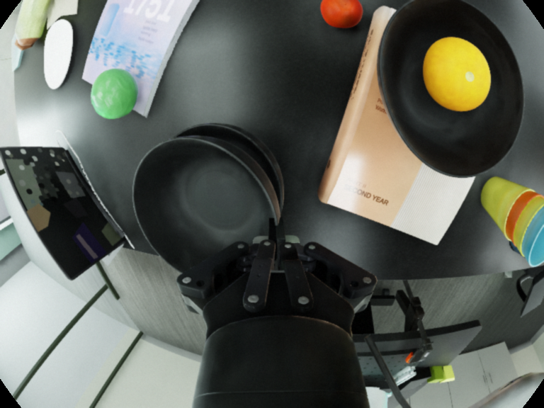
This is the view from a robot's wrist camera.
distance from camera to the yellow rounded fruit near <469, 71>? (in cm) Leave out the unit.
11.1
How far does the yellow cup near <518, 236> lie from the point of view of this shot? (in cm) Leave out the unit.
14.5
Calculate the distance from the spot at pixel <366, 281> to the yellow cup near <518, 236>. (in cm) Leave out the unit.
23.6
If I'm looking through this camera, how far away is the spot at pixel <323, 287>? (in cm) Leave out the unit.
12.2
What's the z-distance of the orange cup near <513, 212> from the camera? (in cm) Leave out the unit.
15.5
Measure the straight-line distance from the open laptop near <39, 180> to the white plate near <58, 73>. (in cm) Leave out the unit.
28.3
